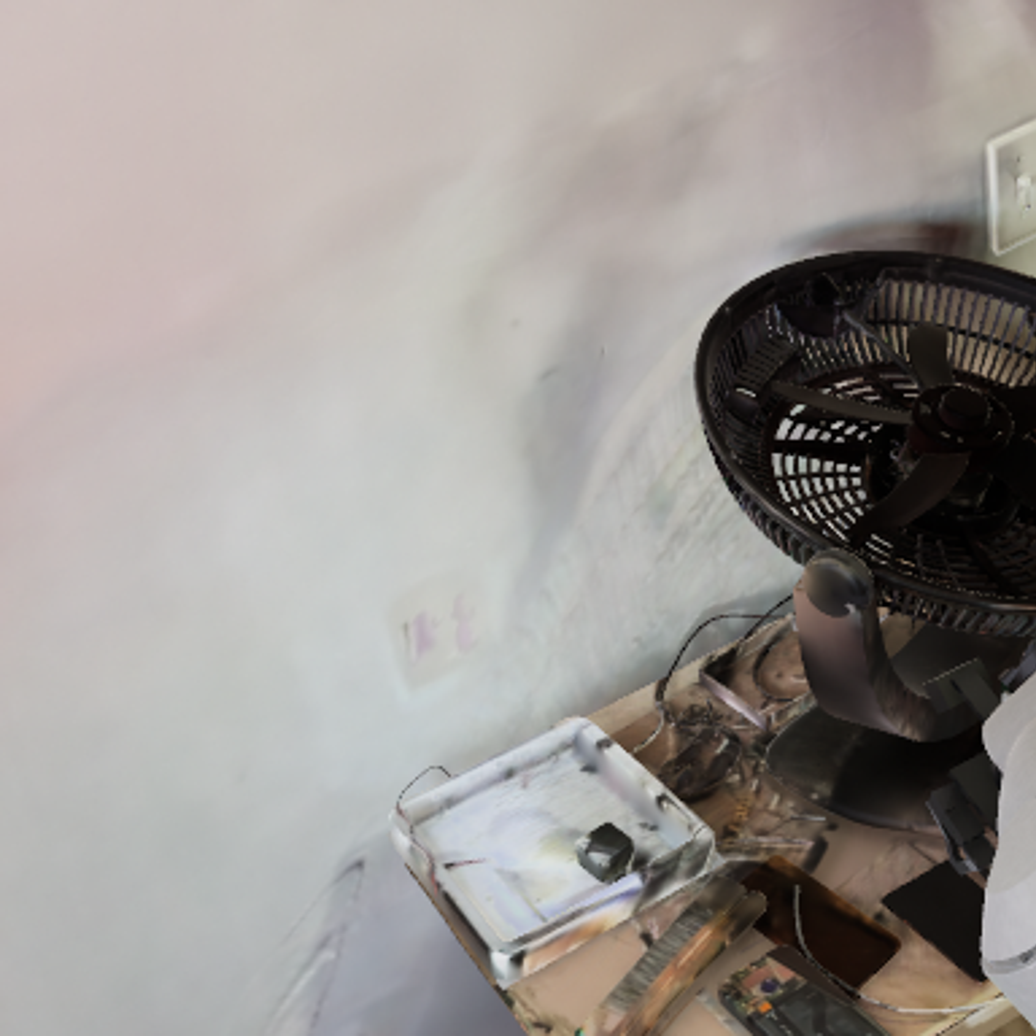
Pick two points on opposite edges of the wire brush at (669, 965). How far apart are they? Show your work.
Physical size: about 4.5 cm
Edge pixels: (650, 946), (690, 985)
Apparent size = sqrt((690 - 650)^2 + (985 - 946)^2) = 56 px
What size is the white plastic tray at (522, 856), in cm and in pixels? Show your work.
Physical size: about 21.8 cm
Edge pixels: (434, 899), (652, 775)
Apparent size = sqrt((652 - 434)^2 + (899 - 775)^2) = 251 px
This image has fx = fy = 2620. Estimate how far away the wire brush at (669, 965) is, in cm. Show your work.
Distance = focal length * physical size / apparent size = 2620 * 4.5 / 56 = 210.5 cm
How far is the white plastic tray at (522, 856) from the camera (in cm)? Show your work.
Distance = focal length * physical size / apparent size = 2620 * 21.8 / 251 = 227.6 cm
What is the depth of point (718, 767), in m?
2.280
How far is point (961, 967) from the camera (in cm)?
207.1
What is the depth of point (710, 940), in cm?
209.3
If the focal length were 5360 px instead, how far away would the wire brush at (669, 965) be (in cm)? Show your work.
Distance = focal length * physical size / apparent size = 5360 * 4.5 / 56 = 430.7 cm
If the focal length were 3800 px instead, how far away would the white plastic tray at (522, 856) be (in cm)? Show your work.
Distance = focal length * physical size / apparent size = 3800 * 21.8 / 251 = 330.0 cm
